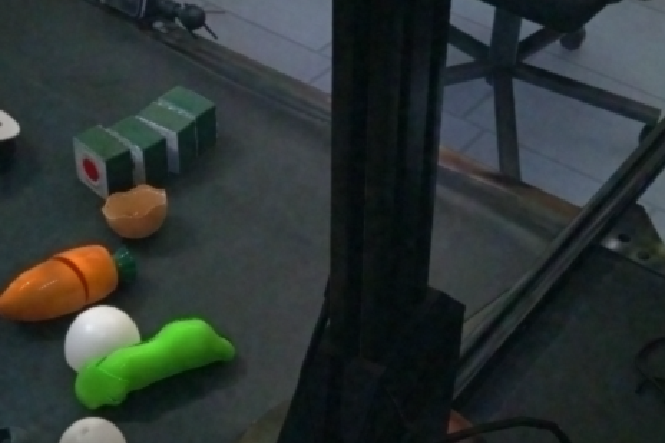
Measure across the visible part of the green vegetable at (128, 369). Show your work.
Actual size ≈ 8.4 cm
Edge pixels: (74, 391), (217, 335)
Size in the image = √((217 - 74)² + (391 - 335)²) = 154 px
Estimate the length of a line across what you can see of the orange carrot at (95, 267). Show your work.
Actual size ≈ 3.2 cm
Edge pixels: (83, 246), (110, 293)
Size in the image = √((110 - 83)² + (293 - 246)²) = 54 px
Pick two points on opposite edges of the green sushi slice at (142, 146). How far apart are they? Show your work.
Actual size ≈ 5.1 cm
Edge pixels: (127, 116), (161, 181)
Size in the image = √((161 - 127)² + (181 - 116)²) = 73 px
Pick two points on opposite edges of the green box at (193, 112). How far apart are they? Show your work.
Actual size ≈ 5.0 cm
Edge pixels: (174, 87), (216, 143)
Size in the image = √((216 - 174)² + (143 - 87)²) = 70 px
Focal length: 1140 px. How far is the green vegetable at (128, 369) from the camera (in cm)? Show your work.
Depth = focal length · actual size / size in the image = 1140 · 8.4 / 154 = 62.2 cm
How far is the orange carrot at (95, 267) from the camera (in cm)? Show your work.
Depth = focal length · actual size / size in the image = 1140 · 3.2 / 54 = 67.6 cm
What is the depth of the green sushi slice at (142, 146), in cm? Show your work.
Depth = focal length · actual size / size in the image = 1140 · 5.1 / 73 = 79.6 cm
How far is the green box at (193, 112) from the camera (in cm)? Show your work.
Depth = focal length · actual size / size in the image = 1140 · 5.0 / 70 = 81.4 cm
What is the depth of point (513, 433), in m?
0.640
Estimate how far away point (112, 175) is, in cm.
75.9
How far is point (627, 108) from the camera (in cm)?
205.5
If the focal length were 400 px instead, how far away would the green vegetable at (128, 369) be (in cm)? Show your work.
Depth = focal length · actual size / size in the image = 400 · 8.4 / 154 = 21.8 cm
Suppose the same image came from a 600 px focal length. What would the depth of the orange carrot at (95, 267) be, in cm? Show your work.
Depth = focal length · actual size / size in the image = 600 · 3.2 / 54 = 35.6 cm
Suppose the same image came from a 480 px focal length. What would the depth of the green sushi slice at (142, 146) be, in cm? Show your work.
Depth = focal length · actual size / size in the image = 480 · 5.1 / 73 = 33.5 cm
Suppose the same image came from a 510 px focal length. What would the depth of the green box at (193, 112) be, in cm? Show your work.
Depth = focal length · actual size / size in the image = 510 · 5.0 / 70 = 36.4 cm
